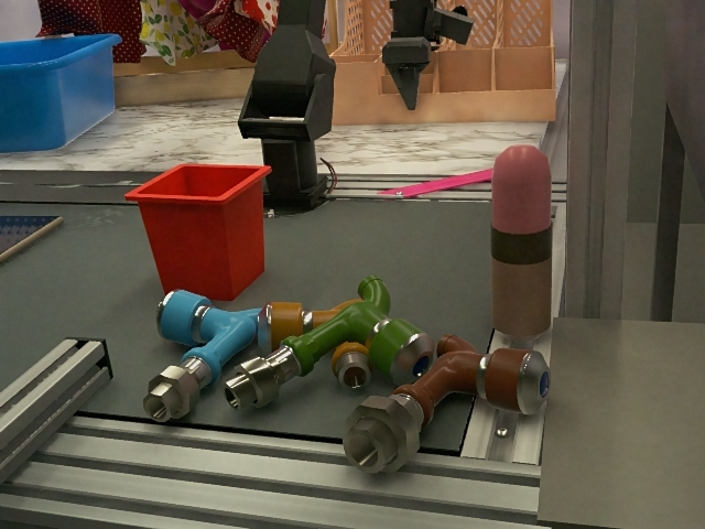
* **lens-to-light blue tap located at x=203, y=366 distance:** 21.4 in
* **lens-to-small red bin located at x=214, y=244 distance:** 26.0 in
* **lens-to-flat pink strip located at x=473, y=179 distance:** 36.5 in
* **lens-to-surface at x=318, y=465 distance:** 18.7 in
